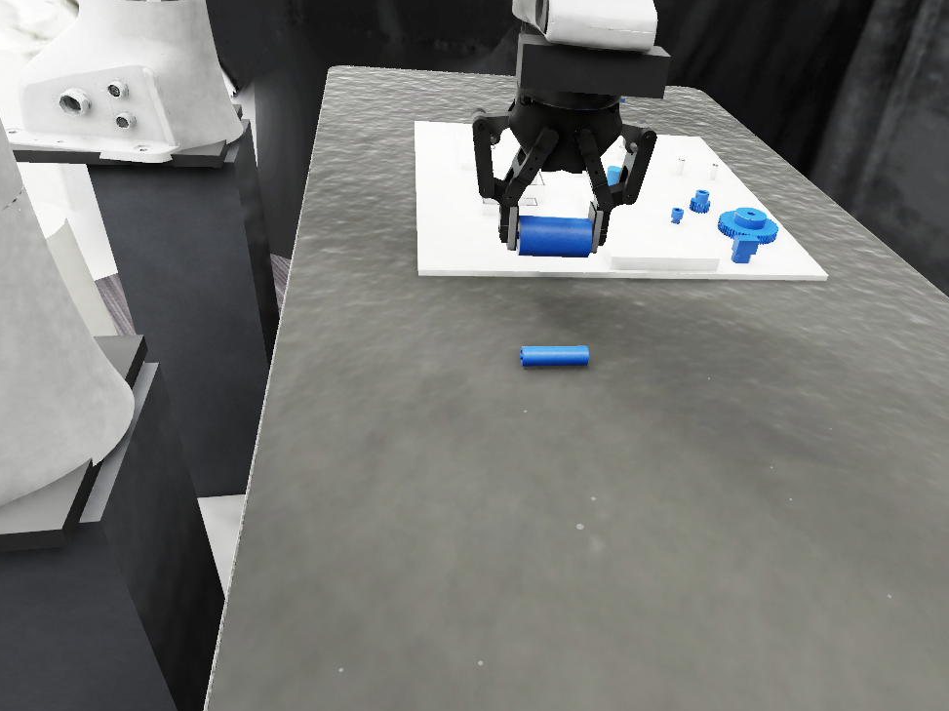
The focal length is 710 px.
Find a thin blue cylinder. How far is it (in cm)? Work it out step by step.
Position in the image: (559, 359)
Edge pixels: (519, 356), (589, 356)
Size in pixels = 589 - 519 = 70 px
Actual size ≈ 5.0 cm
Depth = focal length × actual size / size in pixels = 710 × 5.0 / 70 = 50.7 cm
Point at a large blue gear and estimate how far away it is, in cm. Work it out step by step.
Position in the image: (731, 227)
Edge pixels: (718, 219), (778, 230)
Size in pixels = √((778 - 718)² + (230 - 219)²) = 61 px
Actual size ≈ 6.1 cm
Depth = focal length × actual size / size in pixels = 710 × 6.1 / 61 = 71.0 cm
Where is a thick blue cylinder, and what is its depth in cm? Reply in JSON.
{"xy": [557, 229], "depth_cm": 56.2}
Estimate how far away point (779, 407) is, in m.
0.514
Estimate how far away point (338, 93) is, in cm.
97.4
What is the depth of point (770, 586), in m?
0.383
